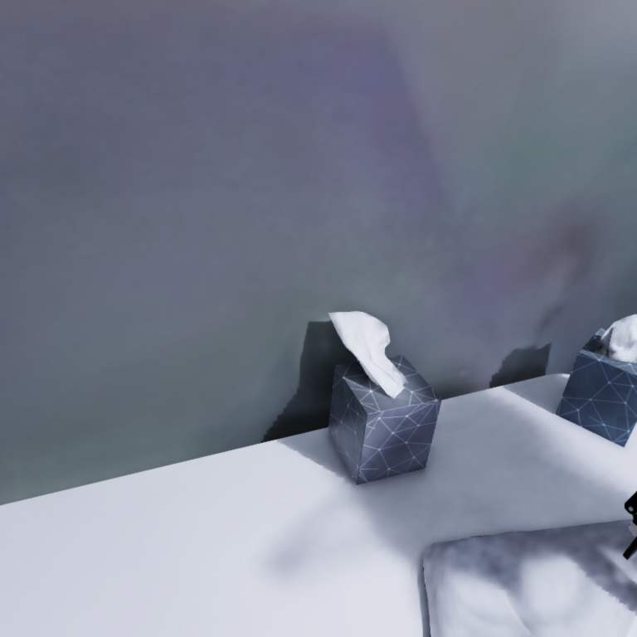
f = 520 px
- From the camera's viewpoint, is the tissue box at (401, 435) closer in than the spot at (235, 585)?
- Nope
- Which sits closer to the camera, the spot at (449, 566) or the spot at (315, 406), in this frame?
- The spot at (449, 566)
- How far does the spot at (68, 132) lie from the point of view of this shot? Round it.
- 50 cm
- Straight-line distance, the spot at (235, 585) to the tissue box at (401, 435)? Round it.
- 27 cm
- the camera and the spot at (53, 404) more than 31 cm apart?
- Yep
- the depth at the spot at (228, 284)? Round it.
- 64 cm
